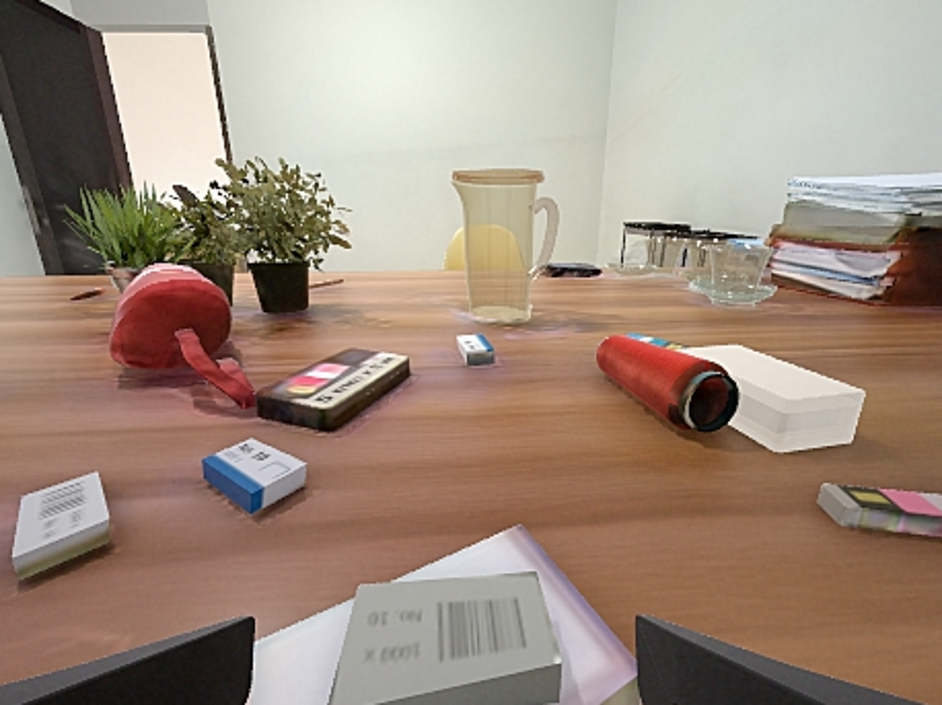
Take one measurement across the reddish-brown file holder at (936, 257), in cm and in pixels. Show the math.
Actual span: about 12.3 cm
Edges: (936, 228), (936, 306)
Span in pixels = 306 - 228 = 78 px
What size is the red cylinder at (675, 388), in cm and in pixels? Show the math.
Actual span: about 11.0 cm
Edges: (598, 365), (738, 407)
Span in pixels = sqrt((738 - 598)^2 + (407 - 365)^2) = 146 px
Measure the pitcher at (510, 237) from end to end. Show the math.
Actual span: about 20.3 cm
Edges: (500, 168), (523, 322)
Span in pixels = sqrt((523 - 500)^2 + (322 - 168)^2) = 156 px
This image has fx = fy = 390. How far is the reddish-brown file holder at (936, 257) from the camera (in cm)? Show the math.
Depth = focal length * actual span / span in pixels = 390 * 12.3 / 78 = 61.5 cm
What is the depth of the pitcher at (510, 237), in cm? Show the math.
Depth = focal length * actual span / span in pixels = 390 * 20.3 / 156 = 50.8 cm
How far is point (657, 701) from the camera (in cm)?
6.8
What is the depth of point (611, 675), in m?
0.10
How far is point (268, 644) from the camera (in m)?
0.11
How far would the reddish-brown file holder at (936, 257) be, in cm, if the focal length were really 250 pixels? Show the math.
Depth = focal length * actual span / span in pixels = 250 * 12.3 / 78 = 39.4 cm
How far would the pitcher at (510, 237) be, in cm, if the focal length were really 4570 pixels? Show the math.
Depth = focal length * actual span / span in pixels = 4570 * 20.3 / 156 = 594.7 cm
